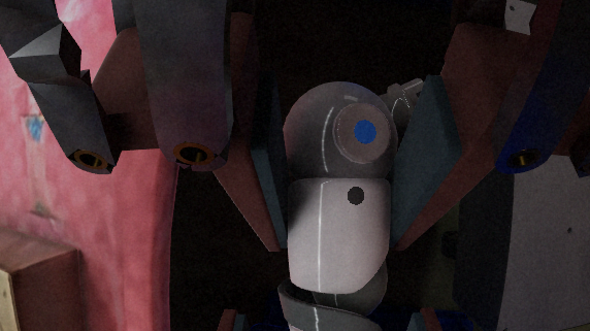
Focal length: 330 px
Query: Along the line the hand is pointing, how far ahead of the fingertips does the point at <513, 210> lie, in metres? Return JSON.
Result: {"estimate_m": 0.288}
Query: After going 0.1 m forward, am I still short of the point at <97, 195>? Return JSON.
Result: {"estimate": false}
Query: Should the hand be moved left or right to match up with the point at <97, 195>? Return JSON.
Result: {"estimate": "left"}
